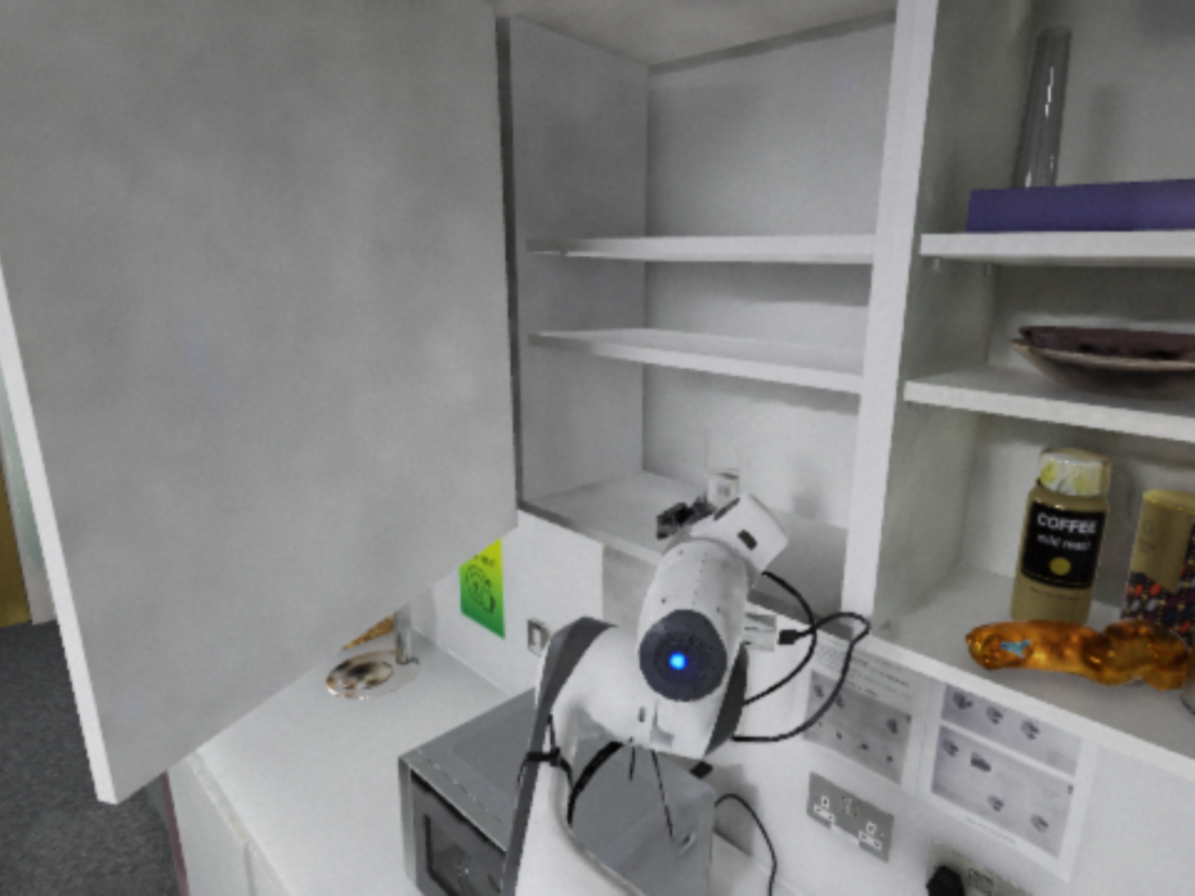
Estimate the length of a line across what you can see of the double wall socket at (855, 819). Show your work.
Physical span ~ 14.2 cm
Endpoints: (809, 791), (890, 840)
Span in pixels = sqrt((890 - 809)**2 + (840 - 791)**2) = 95 px
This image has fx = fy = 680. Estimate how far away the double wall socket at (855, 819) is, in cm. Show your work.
Distance = focal length * physical span / span in pixels = 680 * 14.2 / 95 = 101.6 cm
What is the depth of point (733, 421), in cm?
110.2
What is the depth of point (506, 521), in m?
1.030
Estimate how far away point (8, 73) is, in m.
0.402
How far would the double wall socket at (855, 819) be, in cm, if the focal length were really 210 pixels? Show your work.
Distance = focal length * physical span / span in pixels = 210 * 14.2 / 95 = 31.4 cm
